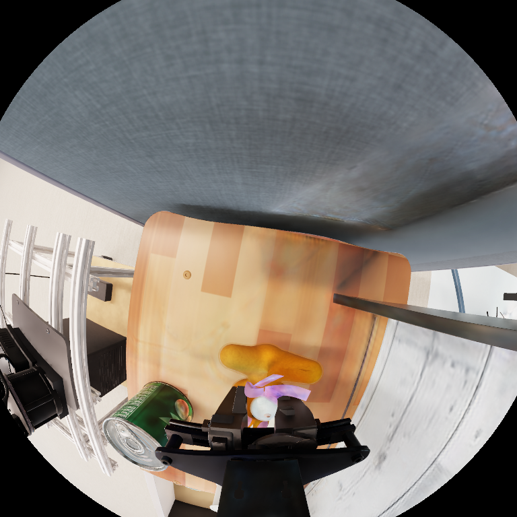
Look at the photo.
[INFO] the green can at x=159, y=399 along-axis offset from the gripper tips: 0.025 m
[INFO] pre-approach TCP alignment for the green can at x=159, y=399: 0.093 m to the left, then 0.030 m down
